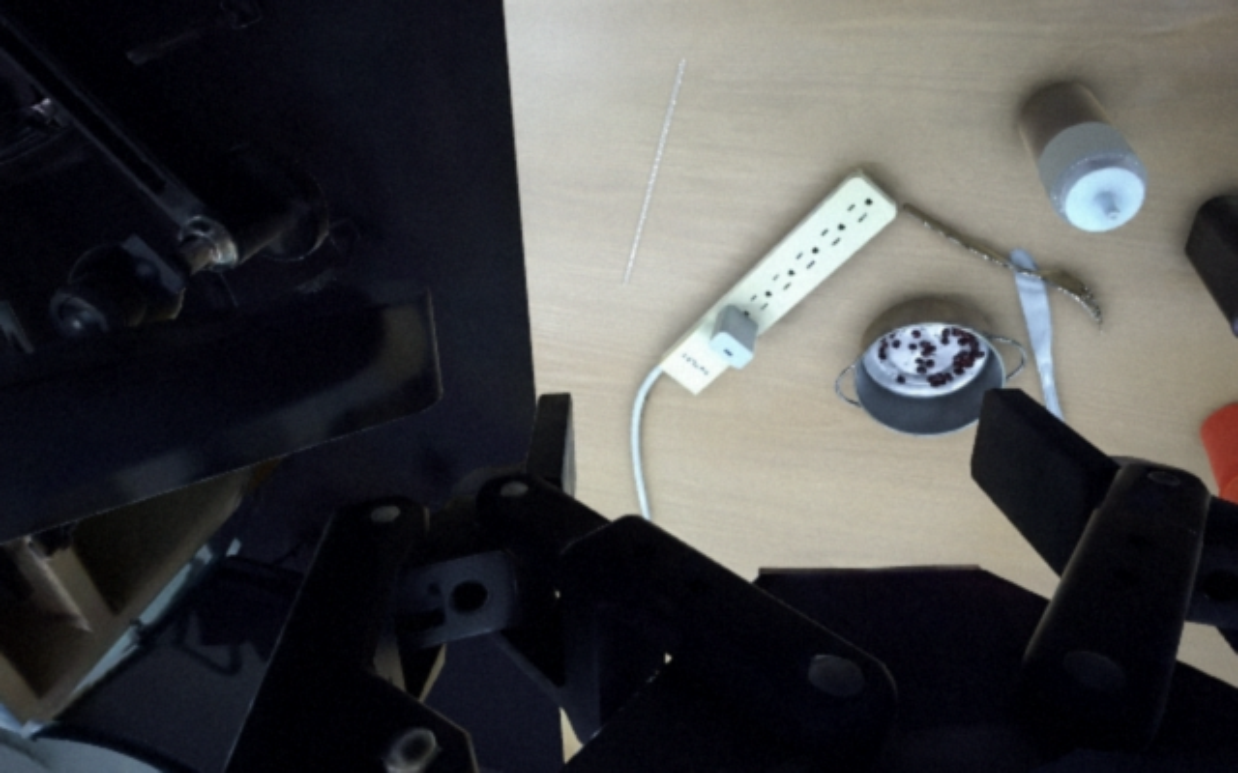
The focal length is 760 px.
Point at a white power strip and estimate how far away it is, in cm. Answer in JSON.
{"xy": [817, 257], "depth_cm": 63.6}
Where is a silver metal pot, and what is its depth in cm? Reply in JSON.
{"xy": [912, 412], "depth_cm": 70.2}
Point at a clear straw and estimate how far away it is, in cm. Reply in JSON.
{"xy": [681, 74], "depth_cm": 59.1}
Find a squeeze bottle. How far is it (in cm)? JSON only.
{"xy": [1057, 153], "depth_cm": 46.1}
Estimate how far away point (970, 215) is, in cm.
60.9
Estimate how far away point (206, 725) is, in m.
1.53
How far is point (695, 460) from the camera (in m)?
0.84
